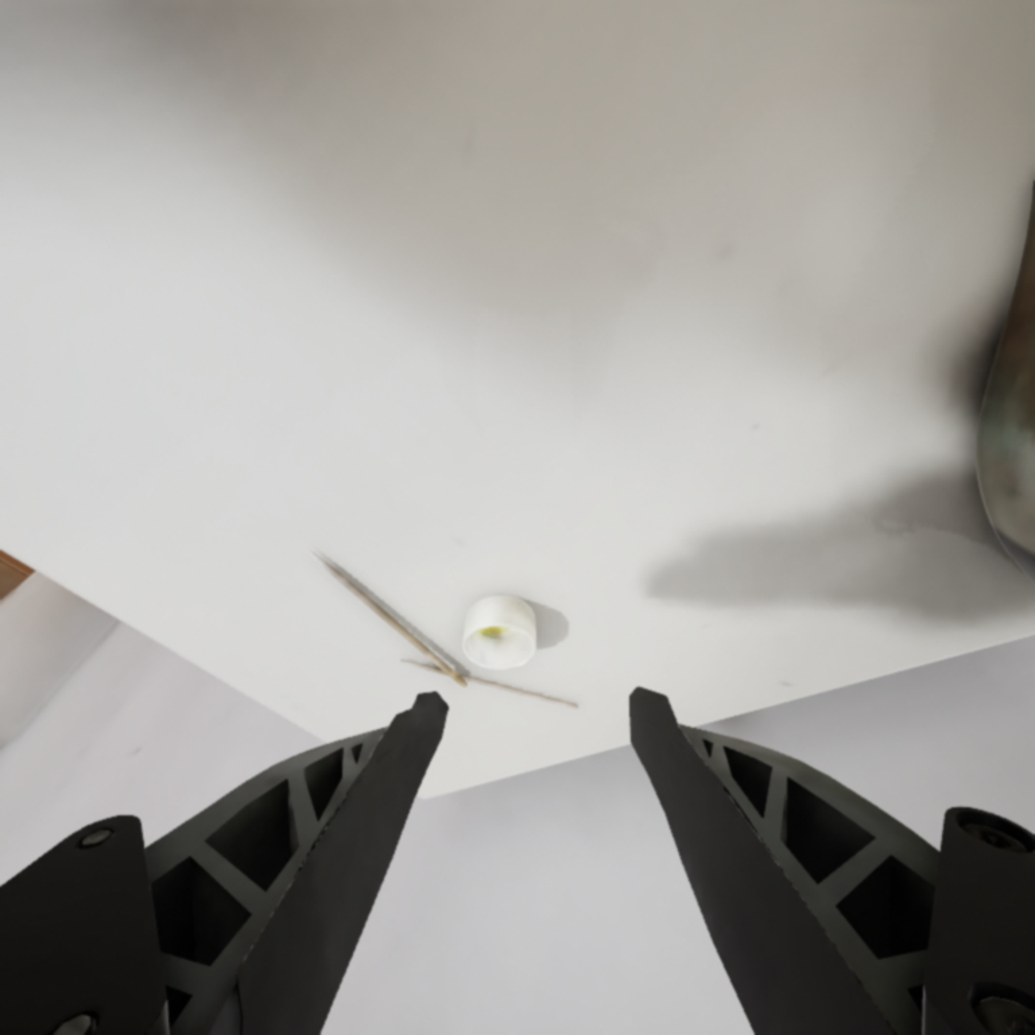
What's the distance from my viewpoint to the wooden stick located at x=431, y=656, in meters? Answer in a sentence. The camera sees the wooden stick located at x=431, y=656 at a depth of 0.217 meters.
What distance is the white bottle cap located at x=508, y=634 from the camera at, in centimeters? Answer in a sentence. In camera coordinates, the white bottle cap located at x=508, y=634 has a depth of 21.2 centimeters.
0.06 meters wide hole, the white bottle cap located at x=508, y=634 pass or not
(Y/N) Y.
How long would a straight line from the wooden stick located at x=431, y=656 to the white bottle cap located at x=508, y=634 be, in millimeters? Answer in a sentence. The actual distance between the wooden stick located at x=431, y=656 and the white bottle cap located at x=508, y=634 is close to 39 millimeters.
